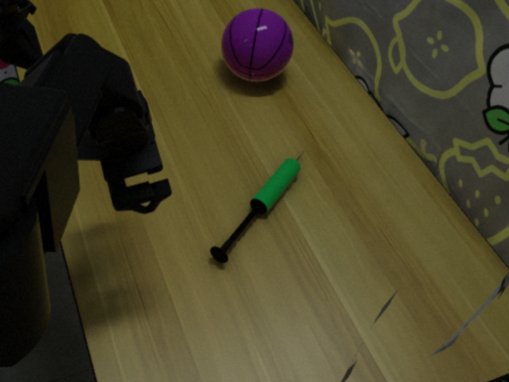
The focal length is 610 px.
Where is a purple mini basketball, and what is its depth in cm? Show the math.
Location: (250, 55)
Opposite edges: (257, 7), (257, 81)
Size in pixels = 81 - 7 = 74 px
True size ~ 12.8 cm
Distance = focal length * true size / size in pixels = 610 * 12.8 / 74 = 105.5 cm
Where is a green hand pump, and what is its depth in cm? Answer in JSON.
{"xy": [273, 188], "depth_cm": 92.9}
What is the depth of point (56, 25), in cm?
121.4
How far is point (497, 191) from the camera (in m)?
0.901
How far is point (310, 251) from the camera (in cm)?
89.1
